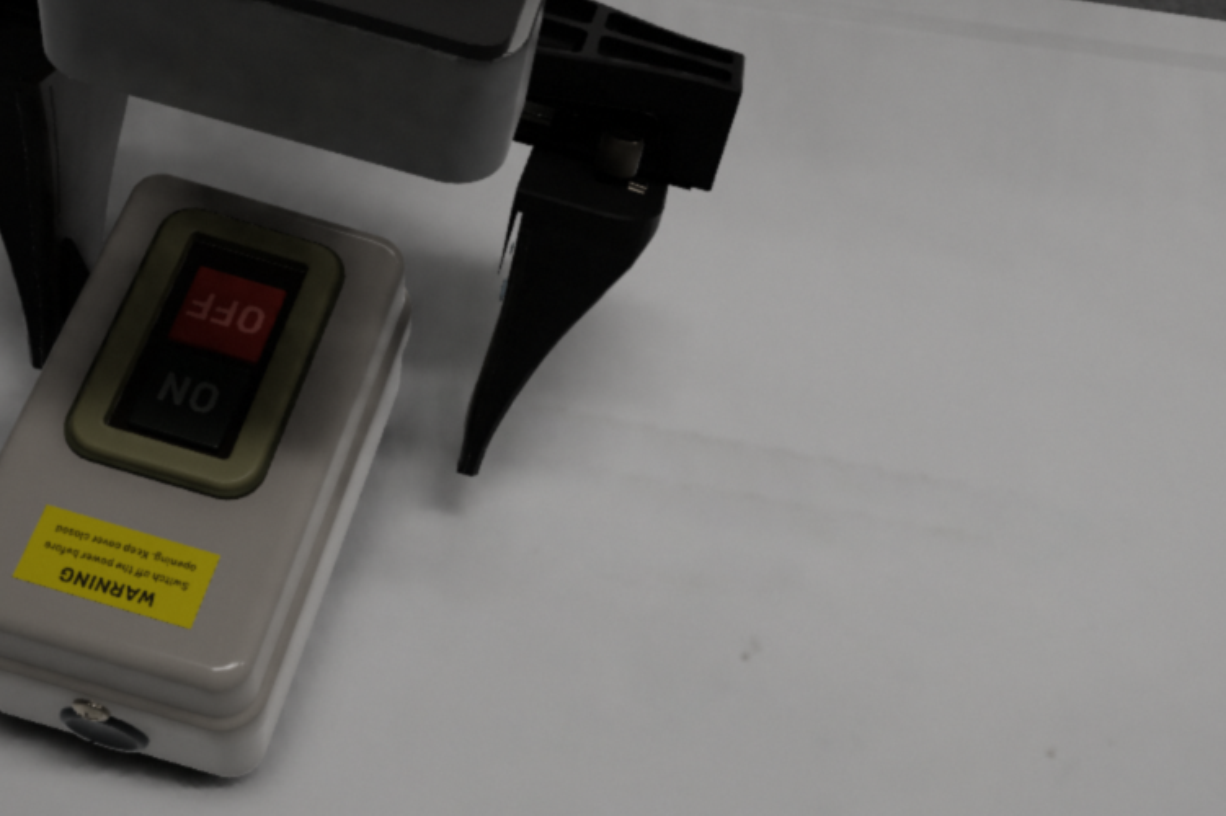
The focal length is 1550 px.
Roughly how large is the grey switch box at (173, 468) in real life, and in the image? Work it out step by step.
Actual span ≈ 10.2 cm
Endpoints: (76, 734), (270, 204)
Span in the image = √((270 − 76)² + (734 − 204)²) = 564 px
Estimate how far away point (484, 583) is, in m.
0.317
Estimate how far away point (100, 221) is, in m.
0.309
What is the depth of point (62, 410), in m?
0.263
